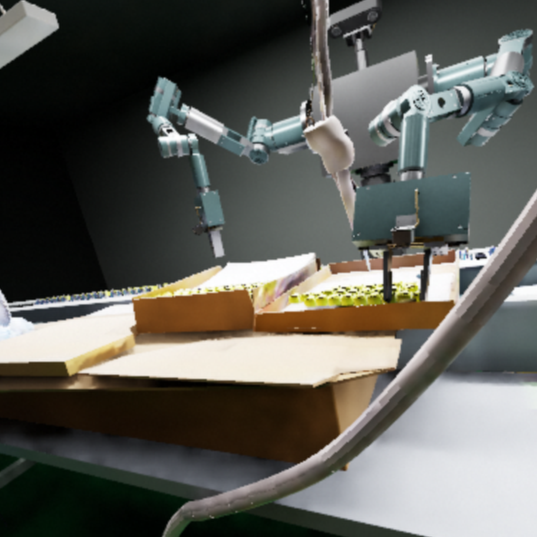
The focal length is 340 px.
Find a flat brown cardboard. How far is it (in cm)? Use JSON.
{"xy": [95, 359], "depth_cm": 52.1}
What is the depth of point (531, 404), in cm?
44.6
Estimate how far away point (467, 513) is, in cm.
31.9
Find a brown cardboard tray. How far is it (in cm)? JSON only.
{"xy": [157, 319], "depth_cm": 62.8}
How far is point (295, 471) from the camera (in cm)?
32.5
